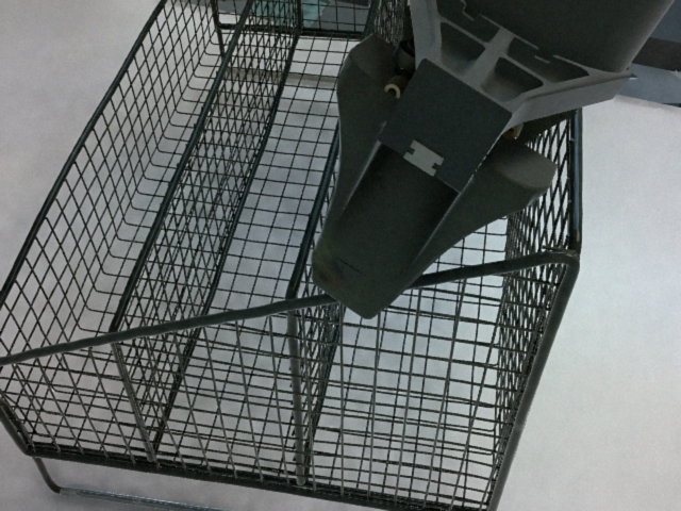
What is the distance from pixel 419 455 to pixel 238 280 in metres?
0.16

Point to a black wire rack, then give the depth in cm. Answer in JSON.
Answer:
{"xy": [551, 323], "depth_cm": 26.9}

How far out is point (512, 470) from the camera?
0.46m

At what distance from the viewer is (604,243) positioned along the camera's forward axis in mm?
556

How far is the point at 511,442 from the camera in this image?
33.4 centimetres

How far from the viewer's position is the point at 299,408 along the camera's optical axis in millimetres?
347

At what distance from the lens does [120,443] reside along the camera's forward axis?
474 mm

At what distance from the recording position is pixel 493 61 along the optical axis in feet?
0.56

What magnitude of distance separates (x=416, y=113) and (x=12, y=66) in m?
0.60

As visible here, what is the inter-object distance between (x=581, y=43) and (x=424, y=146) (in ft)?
0.18

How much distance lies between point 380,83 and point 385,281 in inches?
2.50

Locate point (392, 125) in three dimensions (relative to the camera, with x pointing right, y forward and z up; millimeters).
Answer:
(10, 165, 25)

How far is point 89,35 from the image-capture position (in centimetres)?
70.8

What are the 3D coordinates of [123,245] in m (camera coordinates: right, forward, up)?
(-0.141, 0.564, 0.007)

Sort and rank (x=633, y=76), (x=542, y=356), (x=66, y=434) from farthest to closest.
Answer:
1. (x=633, y=76)
2. (x=66, y=434)
3. (x=542, y=356)

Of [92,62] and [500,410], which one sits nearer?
[500,410]

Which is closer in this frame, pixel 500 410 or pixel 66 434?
pixel 500 410

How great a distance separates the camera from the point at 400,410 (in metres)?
0.48
